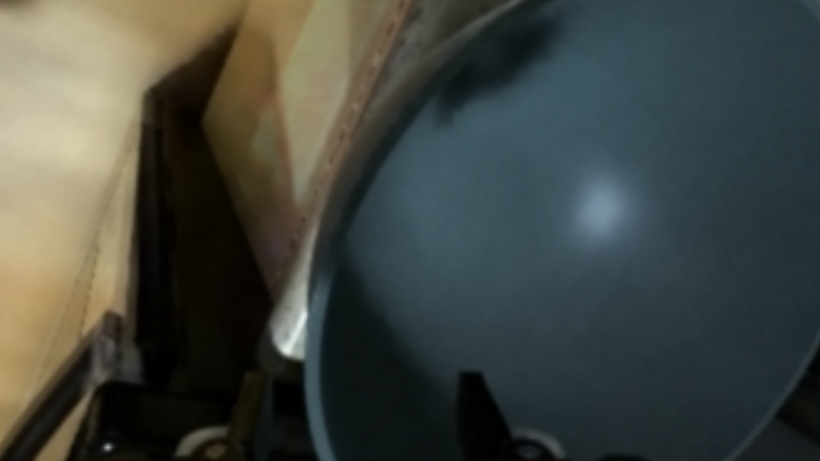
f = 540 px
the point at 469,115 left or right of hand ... right
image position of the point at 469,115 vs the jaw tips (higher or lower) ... higher
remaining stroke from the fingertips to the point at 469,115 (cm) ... 16
